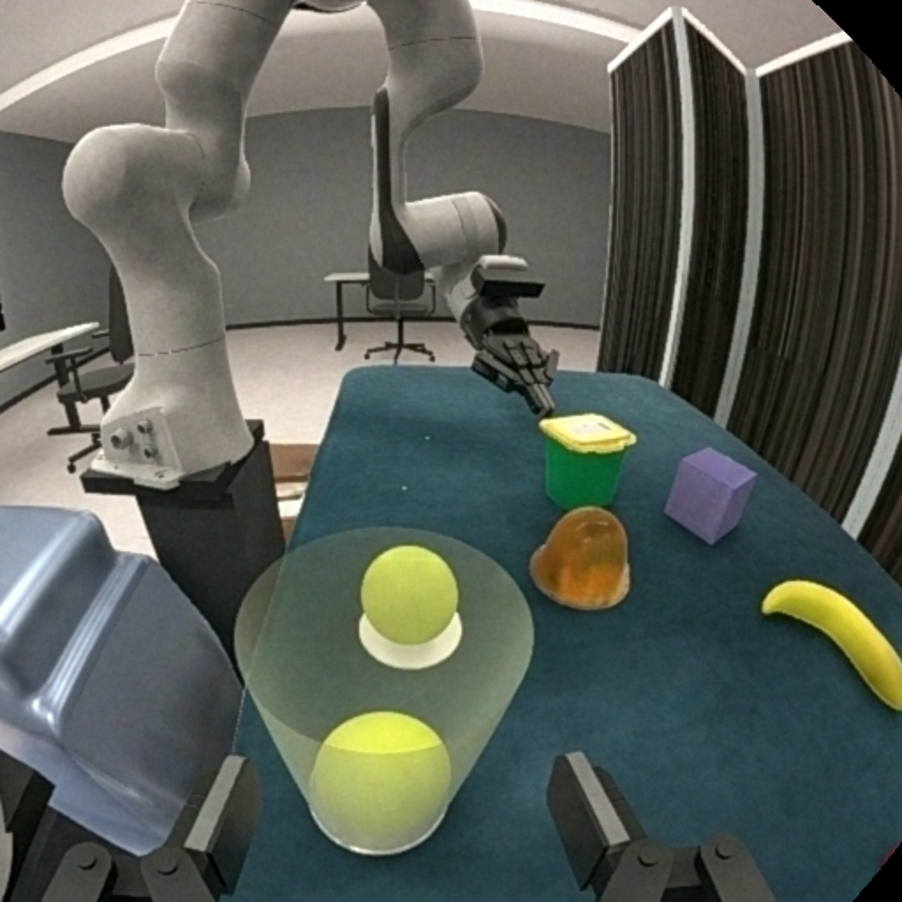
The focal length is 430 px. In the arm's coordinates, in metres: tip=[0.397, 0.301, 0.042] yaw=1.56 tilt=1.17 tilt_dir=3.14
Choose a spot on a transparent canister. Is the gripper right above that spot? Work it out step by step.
Transparent canister: pixel (354, 612)
Spot straight below the gripper: (402, 843)
Error right in the picture ≈ -0.018 m
Error up in the picture ≈ 0.057 m
Picture right, in the arm's axes = (cos(yaw), sin(yaw)) = (cos(1.56), sin(1.56)) = (0.011, 1.000)
Picture up, in the arm's axes = (-sin(yaw), cos(yaw)) = (-1.000, 0.011)
Move = error right × picture right + error up × picture up = -0.018 × (0.011, 1.000) + 0.057 × (-1.000, 0.011) = (-0.057, -0.017) m
Target = tip + move = (0.397, 0.301) + (-0.057, -0.017) = (0.340, 0.284) m
Distance to move = √((-0.057)² + (-0.017)²) = 0.059 m
Lined up (within 0.02 m)? 0.059 ≥ 0.02, so no
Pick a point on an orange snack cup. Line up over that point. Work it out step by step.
Orange snack cup: pixel (580, 554)
Spot straight below the gripper: (402, 843)
Error right in the picture ≈ 0.135 m
Error up in the picture ≈ 0.182 m
Picture right, in the arm's axes = (cos(yaw), sin(yaw)) = (cos(1.56), sin(1.56)) = (0.011, 1.000)
Picture up, in the arm's axes = (-sin(yaw), cos(yaw)) = (-1.000, 0.011)
Move = error right × picture right + error up × picture up = 0.135 × (0.011, 1.000) + 0.182 × (-1.000, 0.011) = (-0.181, 0.137) m
Target = tip + move = (0.397, 0.301) + (-0.181, 0.137) = (0.216, 0.438) m
Distance to move = √((-0.181)² + 0.137²) = 0.227 m
Lined up before the move (within 0.02 m)? 0.227 ≥ 0.02, so no
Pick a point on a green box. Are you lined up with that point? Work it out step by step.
Green box: pixel (571, 471)
Spot straight below the gripper: (402, 843)
Error right in the picture ≈ 0.167 m
Error up in the picture ≈ 0.297 m
Picture right, in the arm's axes = (cos(yaw), sin(yaw)) = (cos(1.56), sin(1.56)) = (0.011, 1.000)
Picture up, in the arm's axes = (-sin(yaw), cos(yaw)) = (-1.000, 0.011)
Move = error right × picture right + error up × picture up = 0.167 × (0.011, 1.000) + 0.297 × (-1.000, 0.011) = (-0.295, 0.170) m
Target = tip + move = (0.397, 0.301) + (-0.295, 0.170) = (0.102, 0.471) m
Distance to move = √((-0.295)² + 0.170²) = 0.340 m
Lined up (within 0.02 m)? 0.340 ≥ 0.02, so no
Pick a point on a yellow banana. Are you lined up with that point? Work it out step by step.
Yellow banana: pixel (841, 621)
Spot straight below the gripper: (402, 843)
Error right in the picture ≈ 0.377 m
Error up in the picture ≈ 0.074 m
Picture right, in the arm's axes = (cos(yaw), sin(yaw)) = (cos(1.56), sin(1.56)) = (0.011, 1.000)
Picture up, in the arm's axes = (-sin(yaw), cos(yaw)) = (-1.000, 0.011)
Move = error right × picture right + error up × picture up = 0.377 × (0.011, 1.000) + 0.074 × (-1.000, 0.011) = (-0.070, 0.378) m
Target = tip + move = (0.397, 0.301) + (-0.070, 0.378) = (0.327, 0.679) m
Distance to move = √((-0.070)² + 0.378²) = 0.384 m
Lined up (within 0.02 m)? 0.384 ≥ 0.02, so no
